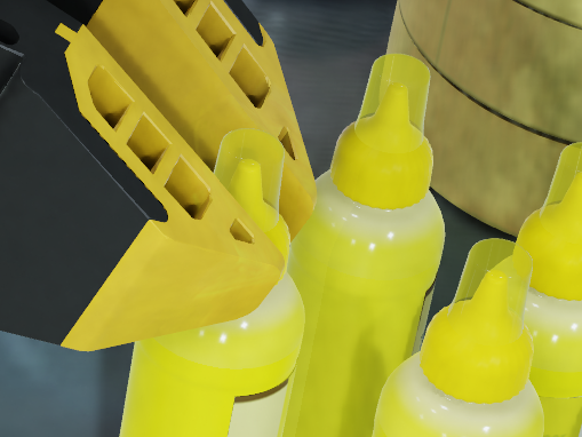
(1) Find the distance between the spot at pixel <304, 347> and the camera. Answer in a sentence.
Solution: The distance between the lens and the spot at pixel <304, 347> is 0.574 m.
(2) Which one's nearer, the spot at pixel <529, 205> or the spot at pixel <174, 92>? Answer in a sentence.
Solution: Between the spot at pixel <529, 205> and the spot at pixel <174, 92>, the lens is nearest to the spot at pixel <174, 92>.
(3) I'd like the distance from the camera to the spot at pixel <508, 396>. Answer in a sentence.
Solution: The photo places the spot at pixel <508, 396> at a depth of 0.513 m.
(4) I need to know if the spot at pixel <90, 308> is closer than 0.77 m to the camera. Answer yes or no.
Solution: yes
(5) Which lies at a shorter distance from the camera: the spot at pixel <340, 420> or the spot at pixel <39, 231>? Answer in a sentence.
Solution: Comparing the spot at pixel <340, 420> with the spot at pixel <39, 231>, the nearer to the camera is the spot at pixel <39, 231>.
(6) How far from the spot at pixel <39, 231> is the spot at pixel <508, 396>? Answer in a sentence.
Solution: The distance from the spot at pixel <508, 396> to the spot at pixel <39, 231> is 0.097 m.
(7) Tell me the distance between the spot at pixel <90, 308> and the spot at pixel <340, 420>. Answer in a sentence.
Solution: The Euclidean distance from the spot at pixel <90, 308> to the spot at pixel <340, 420> measures 0.105 m.
